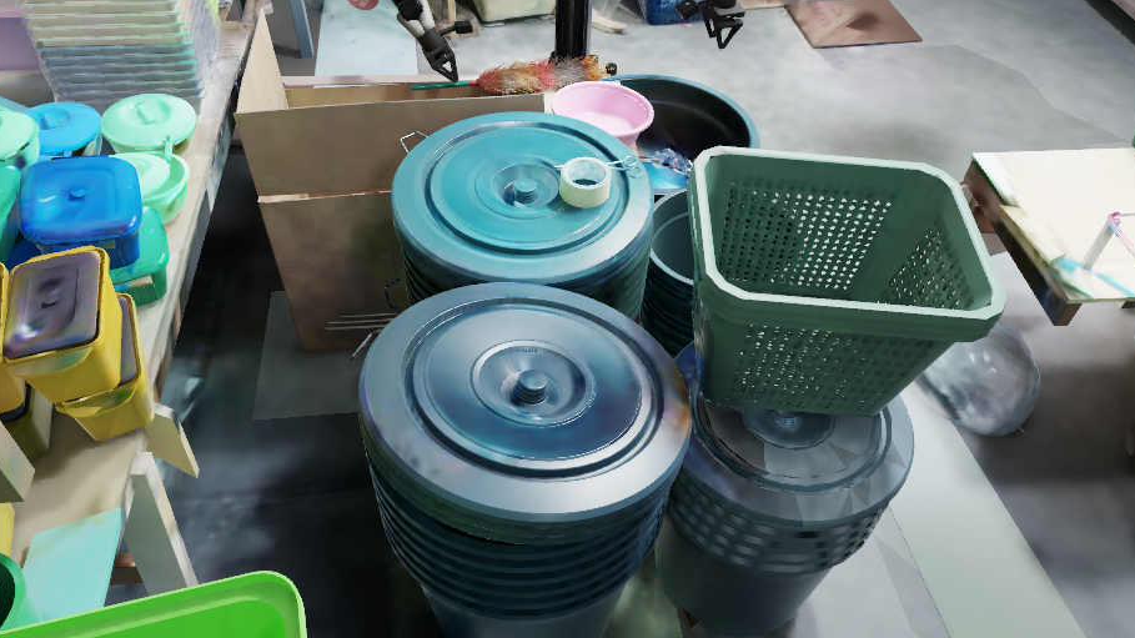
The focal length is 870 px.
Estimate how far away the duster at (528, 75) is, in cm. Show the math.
Real span ≈ 51.6 cm
Opposite edges: (410, 86), (605, 69)
Span in the image = sqrt((605 - 410)^2 + (86 - 69)^2) = 196 px
Depth = focal length * real span / span in the image = 870 * 51.6 / 196 = 229.0 cm
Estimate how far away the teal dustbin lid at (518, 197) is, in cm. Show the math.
Real span ≈ 50.3 cm
Opposite edges: (390, 191), (654, 205)
Span in the image = sqrt((654 - 390)^2 + (205 - 191)^2) = 264 px
Depth = focal length * real span / span in the image = 870 * 50.3 / 264 = 165.8 cm
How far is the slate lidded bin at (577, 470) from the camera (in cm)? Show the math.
Real span ≈ 49.1 cm
Opposite edges: (361, 371), (690, 437)
Span in the image = sqrt((690 - 361)^2 + (437 - 371)^2) = 336 px
Depth = focal length * real span / span in the image = 870 * 49.1 / 336 = 127.1 cm
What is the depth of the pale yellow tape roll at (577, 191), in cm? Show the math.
Real span ≈ 9.3 cm
Opposite edges: (560, 180), (610, 184)
Span in the image = sqrt((610 - 560)^2 + (184 - 180)^2) = 50 px
Depth = focal length * real span / span in the image = 870 * 9.3 / 50 = 161.8 cm
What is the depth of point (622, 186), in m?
1.70
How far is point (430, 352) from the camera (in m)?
1.32
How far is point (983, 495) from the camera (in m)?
2.05
